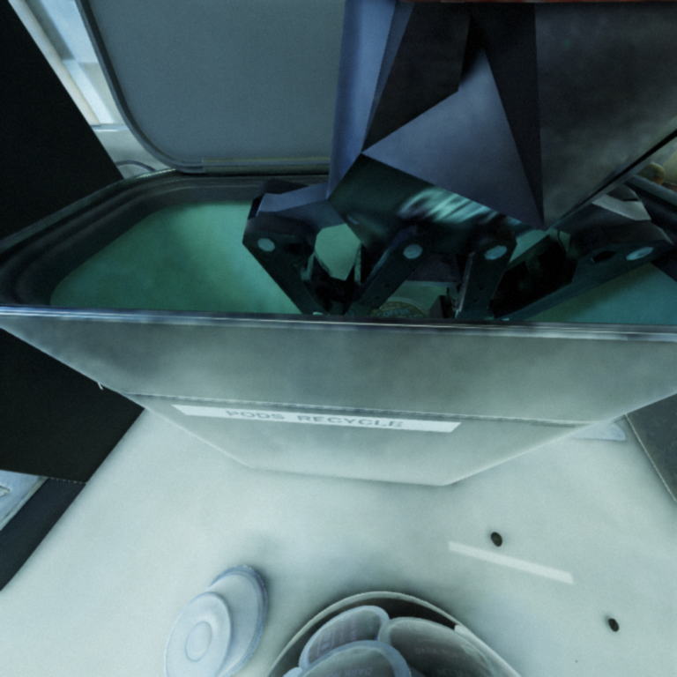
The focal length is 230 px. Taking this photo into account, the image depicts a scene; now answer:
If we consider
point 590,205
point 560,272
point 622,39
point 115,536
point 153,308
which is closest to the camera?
point 622,39

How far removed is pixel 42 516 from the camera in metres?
0.192

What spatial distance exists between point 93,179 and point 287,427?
26.3 centimetres

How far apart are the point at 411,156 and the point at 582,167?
0.026 meters

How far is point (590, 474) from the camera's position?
0.210m

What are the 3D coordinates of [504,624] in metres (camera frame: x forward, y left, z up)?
(0.158, -0.114, -0.197)

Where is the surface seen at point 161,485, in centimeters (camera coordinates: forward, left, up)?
(21.8, 16.8, -14.0)

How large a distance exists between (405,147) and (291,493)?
0.821ft

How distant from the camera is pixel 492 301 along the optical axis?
0.383 ft

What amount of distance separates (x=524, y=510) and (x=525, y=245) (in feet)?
0.710

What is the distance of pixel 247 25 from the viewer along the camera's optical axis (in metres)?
0.098

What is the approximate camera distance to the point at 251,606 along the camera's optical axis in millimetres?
154

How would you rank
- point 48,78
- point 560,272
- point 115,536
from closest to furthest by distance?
point 560,272 < point 48,78 < point 115,536

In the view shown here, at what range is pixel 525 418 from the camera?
0.259 feet

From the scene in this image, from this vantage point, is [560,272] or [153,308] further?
[153,308]

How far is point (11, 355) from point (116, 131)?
0.332m

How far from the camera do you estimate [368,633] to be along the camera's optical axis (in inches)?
4.65

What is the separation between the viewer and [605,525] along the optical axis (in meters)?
0.188

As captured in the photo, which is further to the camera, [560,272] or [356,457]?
[356,457]

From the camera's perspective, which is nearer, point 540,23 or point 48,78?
point 540,23

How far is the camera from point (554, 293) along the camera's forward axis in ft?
0.312

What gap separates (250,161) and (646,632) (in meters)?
0.387

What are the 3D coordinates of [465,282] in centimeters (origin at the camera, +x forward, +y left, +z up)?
(8.6, -4.8, 2.1)
